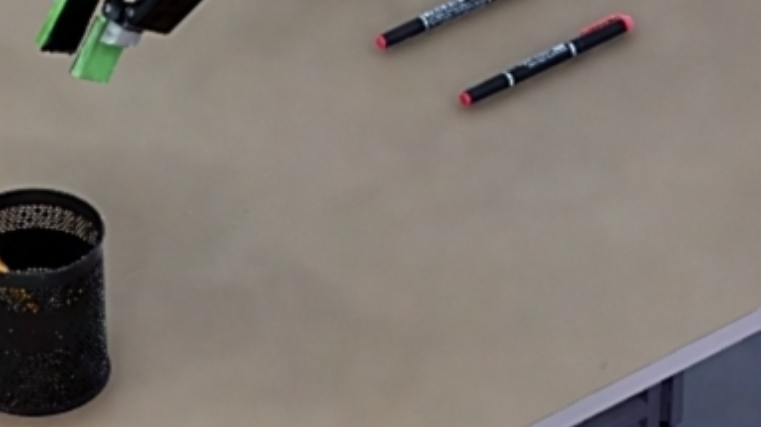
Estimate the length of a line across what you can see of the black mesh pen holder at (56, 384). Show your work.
True size: about 12.7 cm
Edges: (28, 189), (38, 416)
Size in the image = sqrt((38 - 28)^2 + (416 - 189)^2) = 227 px
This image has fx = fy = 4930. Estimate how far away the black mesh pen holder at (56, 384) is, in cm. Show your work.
Distance from the camera = focal length * true size / size in the image = 4930 * 12.7 / 227 = 275.8 cm
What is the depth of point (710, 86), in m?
2.996
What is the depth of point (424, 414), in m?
2.737
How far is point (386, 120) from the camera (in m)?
2.976
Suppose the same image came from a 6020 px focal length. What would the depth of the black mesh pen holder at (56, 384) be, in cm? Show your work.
Distance from the camera = focal length * true size / size in the image = 6020 * 12.7 / 227 = 336.8 cm
